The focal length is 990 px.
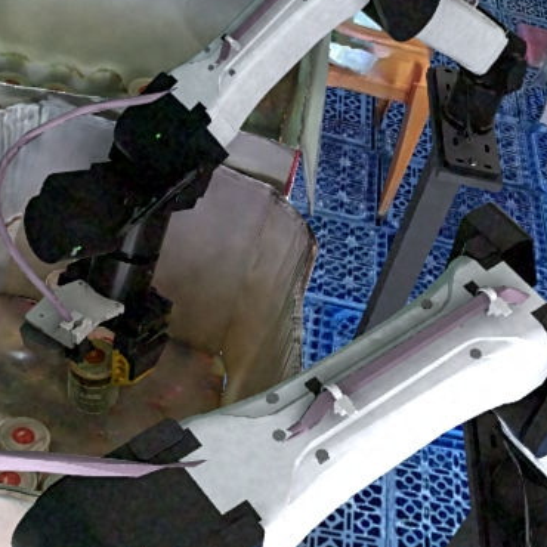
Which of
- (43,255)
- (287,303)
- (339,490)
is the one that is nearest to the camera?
(339,490)

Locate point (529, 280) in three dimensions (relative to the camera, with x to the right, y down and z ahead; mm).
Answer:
(135, 3, 515)

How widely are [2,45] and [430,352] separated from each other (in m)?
1.02

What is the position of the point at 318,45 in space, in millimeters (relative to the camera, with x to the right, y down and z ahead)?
(54, -264, 1192)

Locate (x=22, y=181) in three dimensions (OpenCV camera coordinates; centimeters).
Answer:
(-25.2, -9.1, 105.3)

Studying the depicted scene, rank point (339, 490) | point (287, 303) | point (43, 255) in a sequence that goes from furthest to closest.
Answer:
point (287, 303) → point (43, 255) → point (339, 490)

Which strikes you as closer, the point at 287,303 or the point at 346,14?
the point at 346,14

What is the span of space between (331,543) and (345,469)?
1.54m

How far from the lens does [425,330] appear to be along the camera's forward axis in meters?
0.41

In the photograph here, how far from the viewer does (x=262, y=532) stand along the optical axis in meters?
0.36

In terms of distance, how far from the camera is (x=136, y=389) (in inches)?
44.23

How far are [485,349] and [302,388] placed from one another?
0.08 m

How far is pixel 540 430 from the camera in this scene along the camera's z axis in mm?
486

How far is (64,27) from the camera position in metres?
1.30

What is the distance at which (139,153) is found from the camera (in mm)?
855

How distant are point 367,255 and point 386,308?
101.2 centimetres

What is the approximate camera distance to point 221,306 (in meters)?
1.14

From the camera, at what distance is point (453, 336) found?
1.389 feet

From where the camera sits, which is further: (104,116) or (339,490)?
(104,116)

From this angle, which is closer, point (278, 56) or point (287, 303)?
point (278, 56)

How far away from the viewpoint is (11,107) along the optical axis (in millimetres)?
978

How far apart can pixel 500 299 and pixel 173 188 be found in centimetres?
45.5

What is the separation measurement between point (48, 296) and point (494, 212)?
47.9 cm
